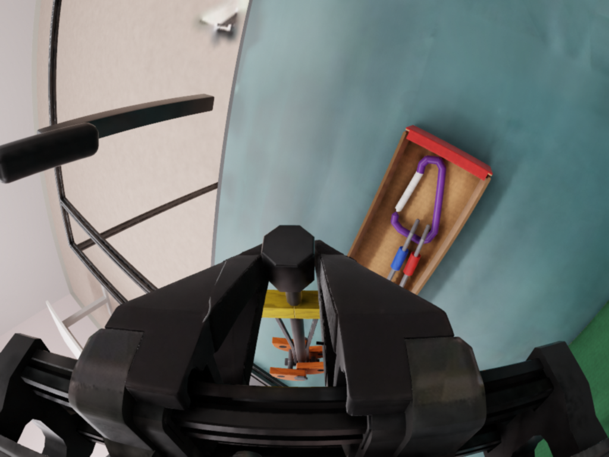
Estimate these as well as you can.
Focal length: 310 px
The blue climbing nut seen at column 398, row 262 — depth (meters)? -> About 0.291 m
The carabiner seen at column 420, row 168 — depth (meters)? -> About 0.256 m
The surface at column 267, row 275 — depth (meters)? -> About 0.121 m
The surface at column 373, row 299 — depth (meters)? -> About 0.071 m
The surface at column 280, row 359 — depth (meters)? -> About 0.484 m
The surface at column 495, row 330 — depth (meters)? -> About 0.282 m
